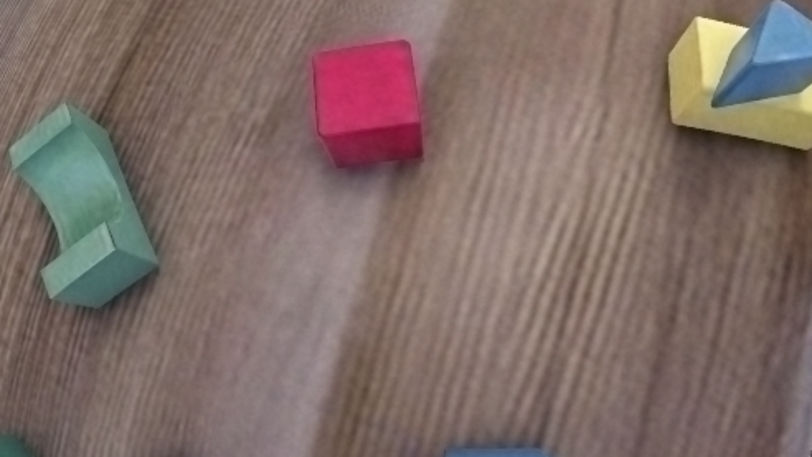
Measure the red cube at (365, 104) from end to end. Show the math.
Actual size ≈ 3.0 cm
Edges: (315, 112), (418, 97)
Apparent size = sqrt((418 - 315)^2 + (112 - 97)^2) = 104 px
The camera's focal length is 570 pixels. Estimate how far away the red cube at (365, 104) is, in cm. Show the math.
Distance = focal length * actual size / apparent size = 570 * 3.0 / 104 = 16.4 cm
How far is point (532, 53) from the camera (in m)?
0.192
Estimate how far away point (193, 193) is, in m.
0.184
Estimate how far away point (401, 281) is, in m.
0.181
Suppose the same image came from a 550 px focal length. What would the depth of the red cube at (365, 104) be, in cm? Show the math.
Distance = focal length * actual size / apparent size = 550 * 3.0 / 104 = 15.9 cm
